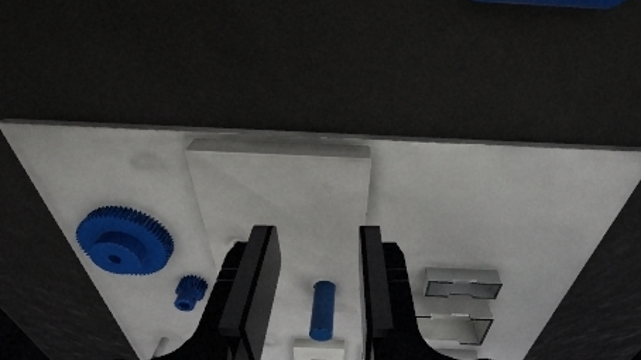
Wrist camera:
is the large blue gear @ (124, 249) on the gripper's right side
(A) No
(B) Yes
A

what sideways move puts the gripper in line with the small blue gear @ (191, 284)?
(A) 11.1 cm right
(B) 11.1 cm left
B

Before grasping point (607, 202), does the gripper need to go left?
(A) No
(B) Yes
A

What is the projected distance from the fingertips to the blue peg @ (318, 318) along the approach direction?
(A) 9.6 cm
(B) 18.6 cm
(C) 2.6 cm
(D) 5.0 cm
D

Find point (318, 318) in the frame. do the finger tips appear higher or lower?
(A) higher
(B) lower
A

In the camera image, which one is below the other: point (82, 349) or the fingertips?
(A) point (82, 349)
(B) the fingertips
A

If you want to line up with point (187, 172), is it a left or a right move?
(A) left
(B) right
A

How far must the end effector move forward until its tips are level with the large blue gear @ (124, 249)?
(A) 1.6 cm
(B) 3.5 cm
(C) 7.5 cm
C

